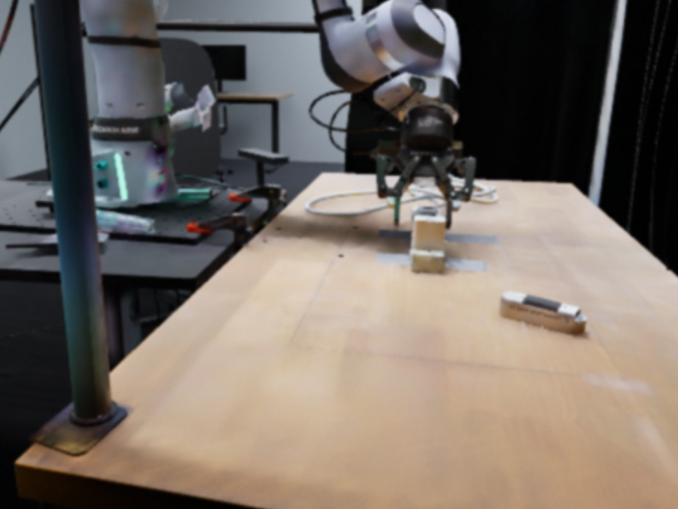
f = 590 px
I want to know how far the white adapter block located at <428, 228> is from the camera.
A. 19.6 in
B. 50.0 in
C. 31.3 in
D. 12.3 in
C
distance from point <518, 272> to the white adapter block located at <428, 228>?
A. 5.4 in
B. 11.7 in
A
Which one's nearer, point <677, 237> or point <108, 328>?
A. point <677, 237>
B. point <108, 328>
A
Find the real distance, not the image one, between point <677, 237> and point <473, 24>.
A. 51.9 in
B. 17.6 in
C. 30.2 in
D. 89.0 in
C
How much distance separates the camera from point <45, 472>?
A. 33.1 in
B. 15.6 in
B
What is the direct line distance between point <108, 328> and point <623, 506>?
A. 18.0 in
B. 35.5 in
B
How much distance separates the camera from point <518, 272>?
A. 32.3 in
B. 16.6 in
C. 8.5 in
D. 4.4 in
A
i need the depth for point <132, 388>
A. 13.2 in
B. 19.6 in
B
